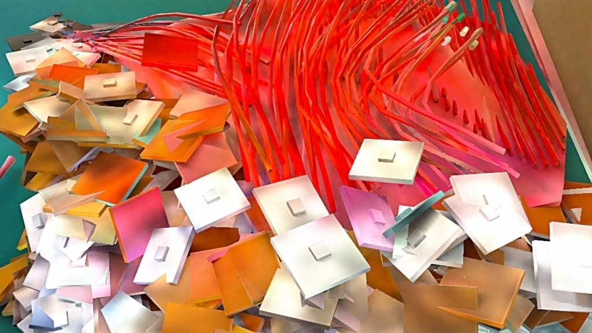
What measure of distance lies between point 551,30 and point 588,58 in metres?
0.080

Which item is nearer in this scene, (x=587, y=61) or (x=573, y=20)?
(x=587, y=61)

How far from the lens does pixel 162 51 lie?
0.849ft

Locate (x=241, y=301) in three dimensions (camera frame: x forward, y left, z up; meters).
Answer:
(0.211, 0.018, -0.044)

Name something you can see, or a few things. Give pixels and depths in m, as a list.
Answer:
- white square tile [202,211]: 0.235 m

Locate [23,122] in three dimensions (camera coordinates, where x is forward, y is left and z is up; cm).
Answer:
(29.2, 12.3, 2.0)

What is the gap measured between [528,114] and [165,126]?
0.203 meters

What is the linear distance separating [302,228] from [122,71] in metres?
0.256

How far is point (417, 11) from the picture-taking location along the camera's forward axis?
13.23 inches

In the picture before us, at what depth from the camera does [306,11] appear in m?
0.334

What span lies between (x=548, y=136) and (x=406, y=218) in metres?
0.169

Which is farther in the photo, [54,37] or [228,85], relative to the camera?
[54,37]

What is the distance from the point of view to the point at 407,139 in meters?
0.253

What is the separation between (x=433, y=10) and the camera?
0.484m

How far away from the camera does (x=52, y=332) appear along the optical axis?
23.9 cm

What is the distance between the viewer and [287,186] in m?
0.222

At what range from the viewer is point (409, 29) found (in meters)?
0.332

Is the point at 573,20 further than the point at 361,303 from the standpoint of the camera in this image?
Yes
